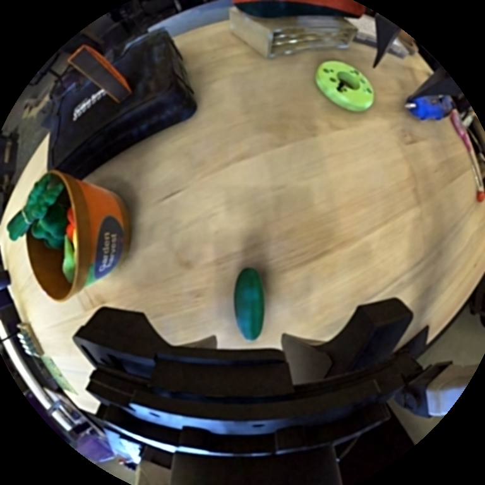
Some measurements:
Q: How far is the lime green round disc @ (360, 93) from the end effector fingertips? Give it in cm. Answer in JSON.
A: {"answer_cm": 32.8}
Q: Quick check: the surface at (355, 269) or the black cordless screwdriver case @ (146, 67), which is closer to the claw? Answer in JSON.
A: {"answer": "surface at (355, 269)"}
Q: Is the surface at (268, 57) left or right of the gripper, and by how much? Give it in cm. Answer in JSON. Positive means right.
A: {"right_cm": 3.2}
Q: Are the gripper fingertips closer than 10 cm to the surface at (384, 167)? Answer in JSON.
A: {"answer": false}
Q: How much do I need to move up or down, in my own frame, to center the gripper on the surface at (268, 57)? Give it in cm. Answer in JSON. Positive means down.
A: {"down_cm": -32.1}
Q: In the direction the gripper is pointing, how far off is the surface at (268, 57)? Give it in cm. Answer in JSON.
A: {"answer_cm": 15.2}
